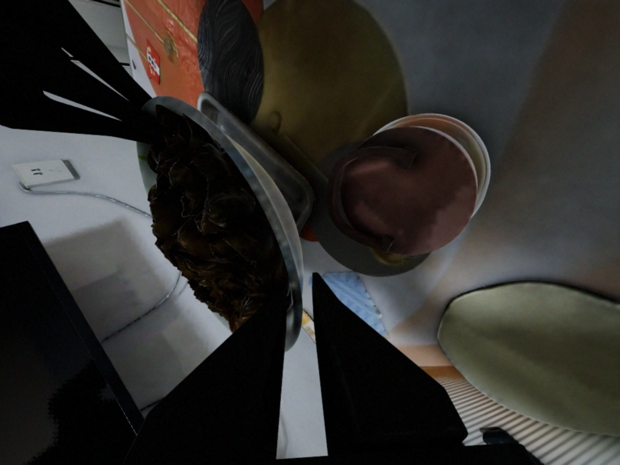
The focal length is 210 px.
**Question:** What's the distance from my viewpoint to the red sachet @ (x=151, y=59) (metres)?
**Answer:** 0.45

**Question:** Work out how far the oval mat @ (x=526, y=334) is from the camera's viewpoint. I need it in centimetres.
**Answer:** 22

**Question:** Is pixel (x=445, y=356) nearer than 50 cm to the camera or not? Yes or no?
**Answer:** Yes.

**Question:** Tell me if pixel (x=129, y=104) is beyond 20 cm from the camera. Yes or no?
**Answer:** No.

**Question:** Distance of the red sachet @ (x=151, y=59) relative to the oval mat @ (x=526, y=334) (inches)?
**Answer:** 31

